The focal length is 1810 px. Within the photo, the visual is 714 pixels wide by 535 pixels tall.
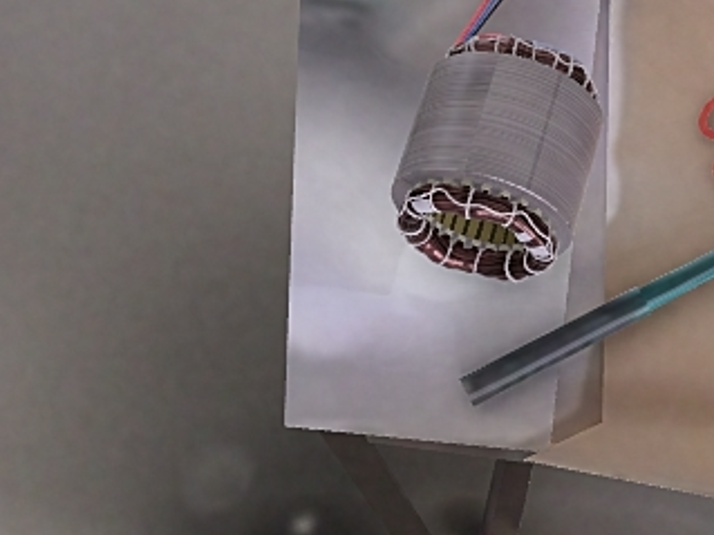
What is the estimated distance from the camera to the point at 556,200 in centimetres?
135.2

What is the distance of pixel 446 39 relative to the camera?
61.92 inches

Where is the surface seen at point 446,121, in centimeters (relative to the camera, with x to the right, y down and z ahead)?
(6.7, -11.0, 136.7)

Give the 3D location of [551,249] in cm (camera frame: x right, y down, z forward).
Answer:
(14.7, -1.3, 136.5)

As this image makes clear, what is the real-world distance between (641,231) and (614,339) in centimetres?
9.6

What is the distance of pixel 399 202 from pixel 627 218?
0.615 feet

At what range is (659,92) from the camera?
1.496 metres

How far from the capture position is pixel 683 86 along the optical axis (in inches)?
58.77

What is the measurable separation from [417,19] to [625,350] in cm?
37.5

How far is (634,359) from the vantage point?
139.4 centimetres

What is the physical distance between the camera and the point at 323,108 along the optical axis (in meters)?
1.570

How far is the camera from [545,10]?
156.3cm

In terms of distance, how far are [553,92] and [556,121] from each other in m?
0.023

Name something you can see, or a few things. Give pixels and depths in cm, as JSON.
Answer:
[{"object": "teal handled mallet", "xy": [482, 381], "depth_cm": 139.4}]

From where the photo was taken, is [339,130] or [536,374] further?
[339,130]

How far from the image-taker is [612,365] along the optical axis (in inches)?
54.95
